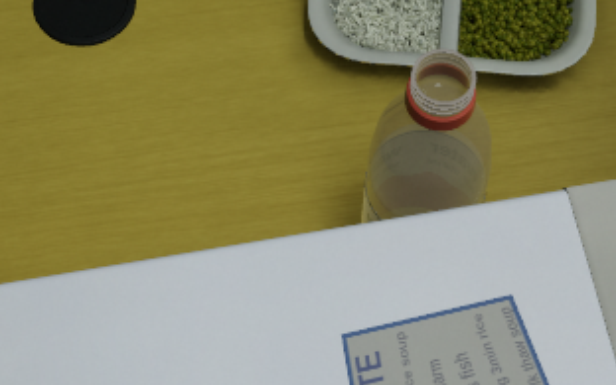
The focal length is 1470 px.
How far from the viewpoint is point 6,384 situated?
0.524 meters

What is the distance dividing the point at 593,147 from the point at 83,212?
0.965ft

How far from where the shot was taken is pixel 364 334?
53.2 centimetres

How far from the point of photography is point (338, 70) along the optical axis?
872 mm

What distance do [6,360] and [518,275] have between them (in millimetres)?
188

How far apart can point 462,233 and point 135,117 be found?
35.0cm

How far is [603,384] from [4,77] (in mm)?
466

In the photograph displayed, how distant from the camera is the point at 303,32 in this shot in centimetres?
88.4

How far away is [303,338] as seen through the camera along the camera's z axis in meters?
0.532

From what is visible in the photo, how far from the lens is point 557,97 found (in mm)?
865

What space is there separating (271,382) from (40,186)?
34.9 centimetres

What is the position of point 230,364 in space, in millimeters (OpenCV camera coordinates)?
(-28, 62, 527)

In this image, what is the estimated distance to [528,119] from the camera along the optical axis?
85.8 cm

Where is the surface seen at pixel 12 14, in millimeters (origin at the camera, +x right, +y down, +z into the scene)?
(-176, -106, 888)

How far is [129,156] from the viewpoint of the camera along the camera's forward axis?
0.846 m

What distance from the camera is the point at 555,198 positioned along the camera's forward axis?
55.7 centimetres

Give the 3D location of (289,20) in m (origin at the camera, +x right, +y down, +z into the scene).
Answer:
(-0.011, -0.103, 0.887)
